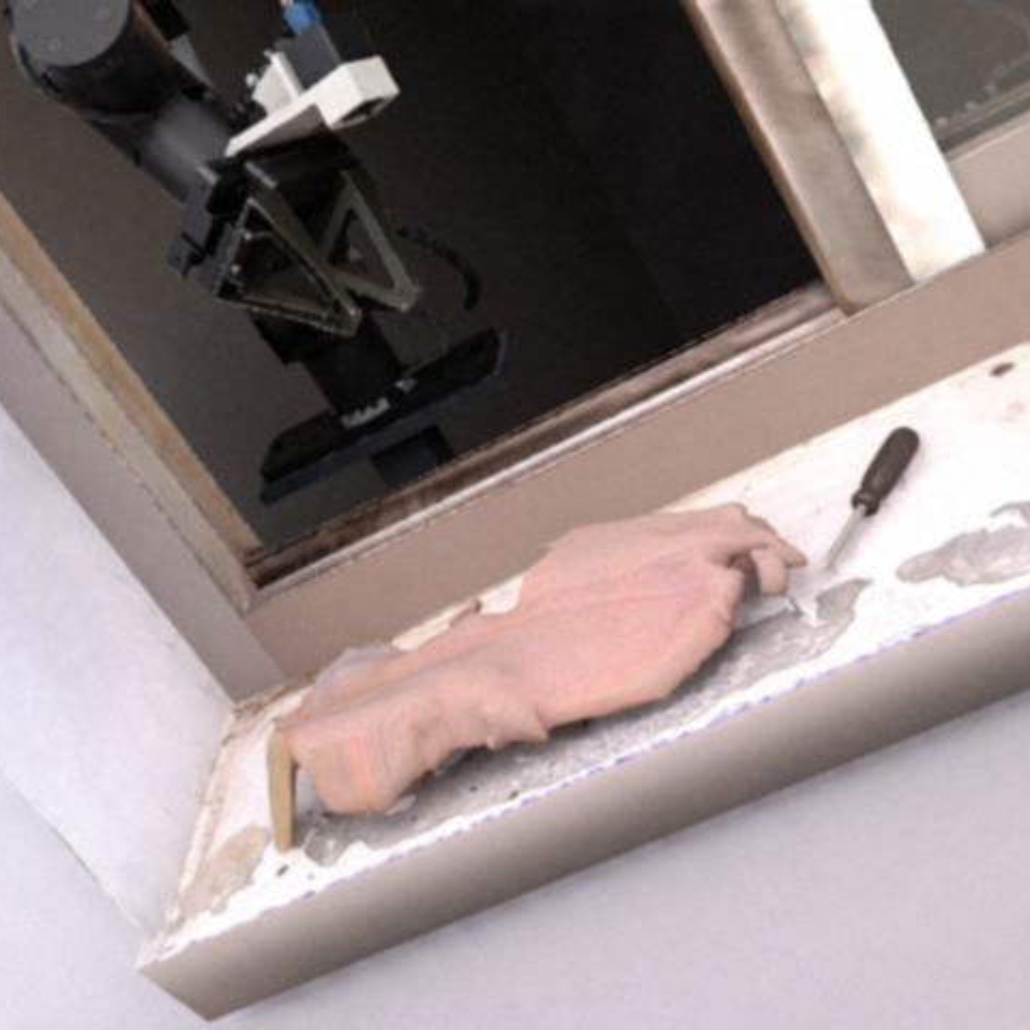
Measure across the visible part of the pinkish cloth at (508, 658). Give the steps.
Physical size ~ 27.0 cm
Edges: (266, 756), (789, 545)
Size in pixels = sqrt((789 - 266)**2 + (756 - 545)**2) = 564 px
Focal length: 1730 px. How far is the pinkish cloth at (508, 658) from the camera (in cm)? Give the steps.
Depth = focal length * physical size / size in pixels = 1730 * 27.0 / 564 = 82.8 cm
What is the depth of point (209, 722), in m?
0.965
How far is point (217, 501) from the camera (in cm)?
101.4
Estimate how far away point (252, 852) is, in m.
0.860
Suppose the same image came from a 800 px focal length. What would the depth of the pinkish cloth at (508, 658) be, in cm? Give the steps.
Depth = focal length * physical size / size in pixels = 800 * 27.0 / 564 = 38.3 cm
